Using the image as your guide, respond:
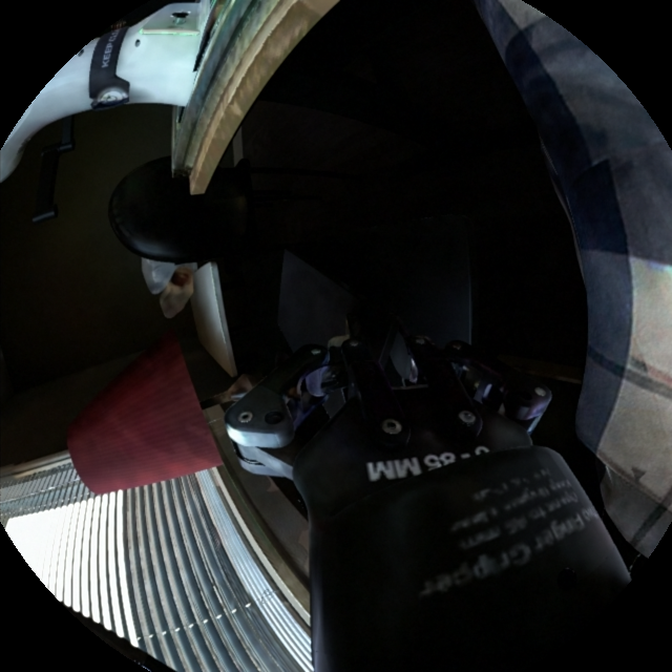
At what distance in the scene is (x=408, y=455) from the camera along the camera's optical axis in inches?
2.75

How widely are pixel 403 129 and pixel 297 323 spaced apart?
506mm

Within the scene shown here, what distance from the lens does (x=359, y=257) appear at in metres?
0.262

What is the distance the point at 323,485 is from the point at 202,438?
276mm

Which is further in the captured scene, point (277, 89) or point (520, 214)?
point (520, 214)

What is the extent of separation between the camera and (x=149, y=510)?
32.3cm

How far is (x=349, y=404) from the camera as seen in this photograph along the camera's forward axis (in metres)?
0.091

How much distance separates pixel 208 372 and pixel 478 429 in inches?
44.20

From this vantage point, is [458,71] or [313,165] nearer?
[458,71]

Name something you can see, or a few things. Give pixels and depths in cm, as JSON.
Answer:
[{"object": "red lamp", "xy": [141, 436], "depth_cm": 23.8}, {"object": "black chair", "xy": [142, 201], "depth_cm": 49.2}]

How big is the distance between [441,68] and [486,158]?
1.354 feet

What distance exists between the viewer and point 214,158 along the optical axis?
355mm

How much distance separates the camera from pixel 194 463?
0.281 m

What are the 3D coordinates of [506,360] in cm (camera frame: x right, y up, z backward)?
(52.8, -7.6, -69.9)

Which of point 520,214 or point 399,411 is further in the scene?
point 520,214

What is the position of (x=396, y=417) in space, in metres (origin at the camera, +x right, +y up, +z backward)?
(0.018, -0.025, -0.076)

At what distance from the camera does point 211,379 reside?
93.4 centimetres

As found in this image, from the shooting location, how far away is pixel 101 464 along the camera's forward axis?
21.0 centimetres
